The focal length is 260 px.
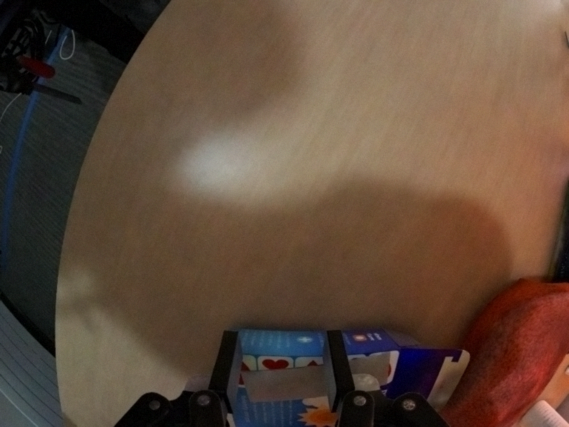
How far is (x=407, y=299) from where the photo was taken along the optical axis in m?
0.153

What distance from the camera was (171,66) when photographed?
132 millimetres

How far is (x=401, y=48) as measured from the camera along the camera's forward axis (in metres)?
0.129

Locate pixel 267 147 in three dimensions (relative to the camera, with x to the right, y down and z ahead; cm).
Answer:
(-0.9, -3.7, 14.0)

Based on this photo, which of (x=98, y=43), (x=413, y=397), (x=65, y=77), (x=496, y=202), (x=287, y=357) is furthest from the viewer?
(x=65, y=77)

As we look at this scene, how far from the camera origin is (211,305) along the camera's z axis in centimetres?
15.5

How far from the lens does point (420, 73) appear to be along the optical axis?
0.430 ft

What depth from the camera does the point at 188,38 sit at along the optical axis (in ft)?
0.424

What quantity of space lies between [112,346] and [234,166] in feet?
0.602

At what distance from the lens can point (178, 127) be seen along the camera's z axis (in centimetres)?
13.8

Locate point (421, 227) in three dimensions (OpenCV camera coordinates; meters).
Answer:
(0.086, 0.009, 0.146)

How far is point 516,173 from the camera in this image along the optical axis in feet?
0.456

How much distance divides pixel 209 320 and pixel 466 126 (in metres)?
0.217

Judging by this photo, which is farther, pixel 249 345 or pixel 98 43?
pixel 98 43

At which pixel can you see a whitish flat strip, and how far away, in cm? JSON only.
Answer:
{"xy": [265, 387], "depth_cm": 12.4}

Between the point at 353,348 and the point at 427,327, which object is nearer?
the point at 353,348

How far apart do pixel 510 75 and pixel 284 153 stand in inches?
7.78

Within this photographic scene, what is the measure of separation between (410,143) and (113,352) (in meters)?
0.277
